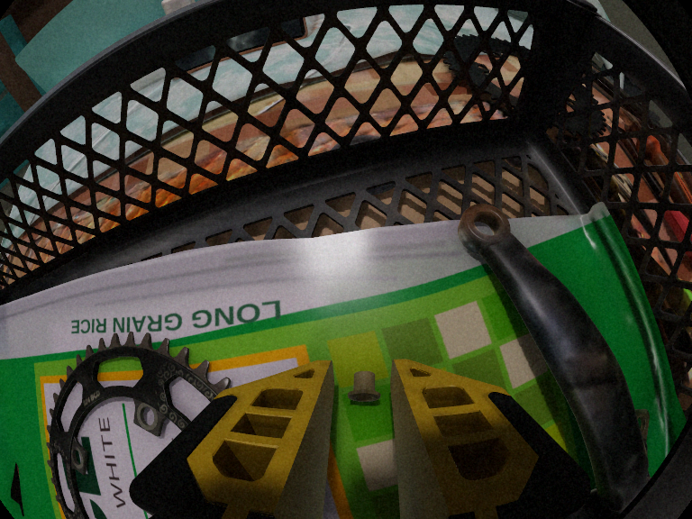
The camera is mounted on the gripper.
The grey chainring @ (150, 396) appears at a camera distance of ten centimetres.
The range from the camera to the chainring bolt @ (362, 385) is nine centimetres.
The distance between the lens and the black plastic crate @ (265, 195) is fifteen centimetres.
